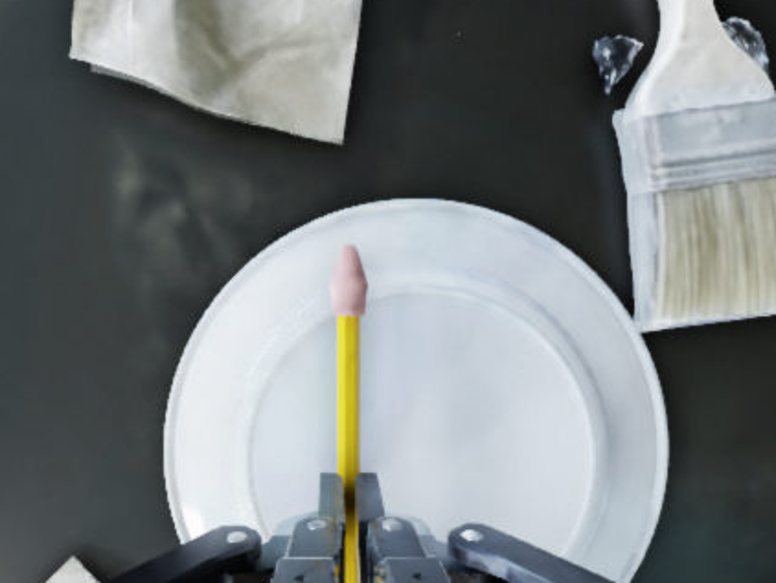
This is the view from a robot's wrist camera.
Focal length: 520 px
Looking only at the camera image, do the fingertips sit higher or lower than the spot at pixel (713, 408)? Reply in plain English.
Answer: The fingertips are lower in the camera image.
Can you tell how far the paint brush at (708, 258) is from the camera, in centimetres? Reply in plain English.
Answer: The estimated depth of the paint brush from the camera is 18.4 centimeters.
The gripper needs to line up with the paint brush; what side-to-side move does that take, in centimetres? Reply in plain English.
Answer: Measured sideways from the fingers, the position of the paint brush is 12.9 centimeters to the right.
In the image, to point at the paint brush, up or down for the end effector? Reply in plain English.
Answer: Judging by the wrist camera, the tool tip reaches alignment with the paint brush by moving up.
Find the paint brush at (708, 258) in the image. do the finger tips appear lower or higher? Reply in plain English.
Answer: The finger tips are lower in the image.
